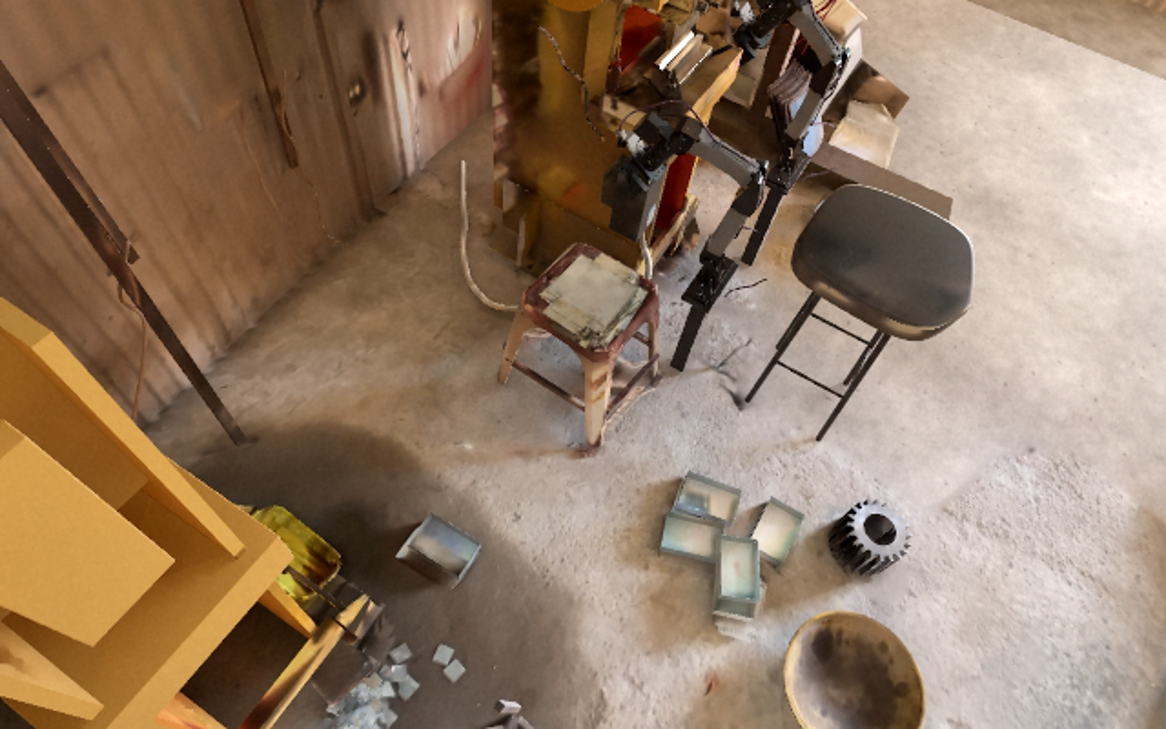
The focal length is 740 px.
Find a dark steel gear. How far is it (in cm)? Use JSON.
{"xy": [846, 533], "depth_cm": 235.8}
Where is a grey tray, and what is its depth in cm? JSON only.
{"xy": [731, 585], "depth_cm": 229.0}
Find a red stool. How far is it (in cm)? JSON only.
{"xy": [591, 359], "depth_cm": 220.5}
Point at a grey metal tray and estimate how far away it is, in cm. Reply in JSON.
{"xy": [787, 520], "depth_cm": 247.3}
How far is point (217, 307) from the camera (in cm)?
247.4
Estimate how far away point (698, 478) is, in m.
2.50
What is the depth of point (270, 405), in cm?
252.2
